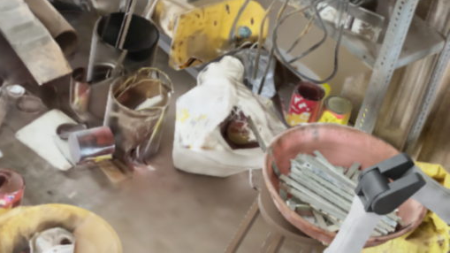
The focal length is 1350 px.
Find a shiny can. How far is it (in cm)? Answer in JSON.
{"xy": [88, 147], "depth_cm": 445.6}
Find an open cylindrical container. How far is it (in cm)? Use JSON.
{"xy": [139, 129], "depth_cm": 450.3}
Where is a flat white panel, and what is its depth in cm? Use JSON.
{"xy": [41, 134], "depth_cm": 460.5}
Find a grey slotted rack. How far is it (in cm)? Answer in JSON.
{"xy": [406, 44], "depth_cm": 421.7}
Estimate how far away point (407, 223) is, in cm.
353.2
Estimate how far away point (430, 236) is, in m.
4.316
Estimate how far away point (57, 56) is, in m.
4.720
